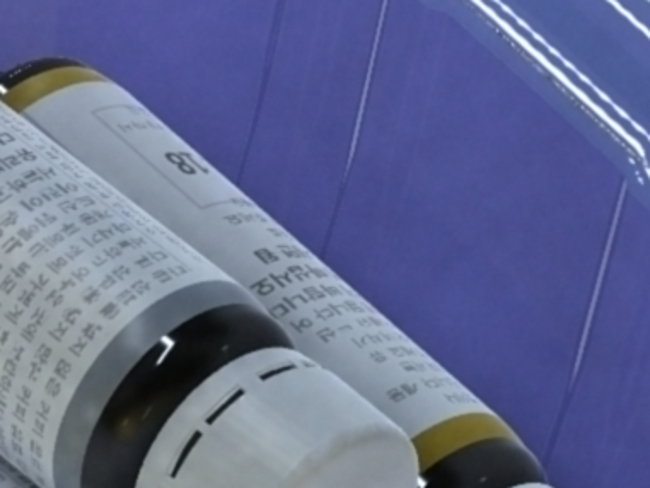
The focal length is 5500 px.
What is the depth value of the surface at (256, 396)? 0.45 m
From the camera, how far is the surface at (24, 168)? 0.46 m
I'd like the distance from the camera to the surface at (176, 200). 0.48 m
